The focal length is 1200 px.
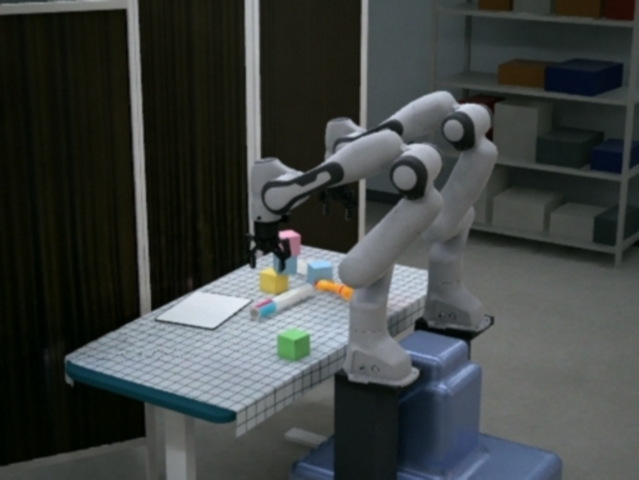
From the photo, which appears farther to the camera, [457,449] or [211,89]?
[211,89]

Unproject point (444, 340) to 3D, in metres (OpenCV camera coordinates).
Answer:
(0.388, 0.311, 3.713)

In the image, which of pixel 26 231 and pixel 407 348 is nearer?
pixel 407 348

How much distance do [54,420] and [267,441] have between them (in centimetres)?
93.0

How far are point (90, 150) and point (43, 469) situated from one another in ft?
4.30

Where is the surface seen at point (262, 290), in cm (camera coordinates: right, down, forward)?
(-20.0, 17.8, 422.1)

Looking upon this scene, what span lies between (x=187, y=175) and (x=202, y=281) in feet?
1.44

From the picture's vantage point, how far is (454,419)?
3613 mm

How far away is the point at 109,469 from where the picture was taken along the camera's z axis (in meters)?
4.50

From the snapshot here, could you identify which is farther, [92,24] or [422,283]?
[422,283]

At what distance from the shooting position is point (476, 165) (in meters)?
3.67

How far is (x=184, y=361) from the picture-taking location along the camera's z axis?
3616mm

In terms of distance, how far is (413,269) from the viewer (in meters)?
4.46

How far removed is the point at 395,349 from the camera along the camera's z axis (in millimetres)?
3454

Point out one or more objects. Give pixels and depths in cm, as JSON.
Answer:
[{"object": "plastic wrap roll", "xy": [270, 305], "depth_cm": 398.4}, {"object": "white board", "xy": [195, 309], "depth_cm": 403.8}, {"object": "yellow foam cube", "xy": [266, 284], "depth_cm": 420.3}, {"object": "green foam cube", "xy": [296, 339], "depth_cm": 361.0}, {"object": "blue foam cube", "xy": [313, 268], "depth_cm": 424.8}]

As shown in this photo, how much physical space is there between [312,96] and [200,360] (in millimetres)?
1488

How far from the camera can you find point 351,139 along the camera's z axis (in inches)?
150.08

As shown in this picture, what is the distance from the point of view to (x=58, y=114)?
12.662 feet
